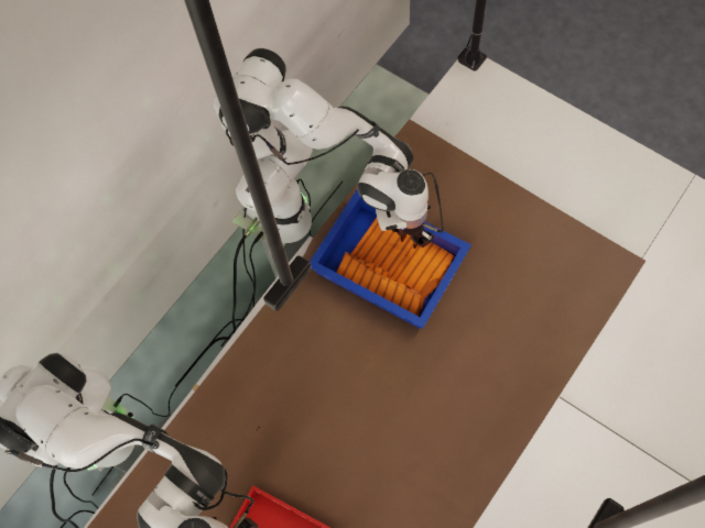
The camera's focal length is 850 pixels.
the spot at pixel column 500, row 103 depth value: 2.61 metres
the spot at pixel column 697, row 205 depth from viewpoint: 2.45 metres
the tub @ column 331, row 255 camera range: 2.44 metres
depth at the spot at pixel column 371, row 400: 2.27 metres
the spot at pixel column 674, row 470 distance from lens: 2.16 metres
camera depth of the spot at pixel column 477, row 128: 2.58 metres
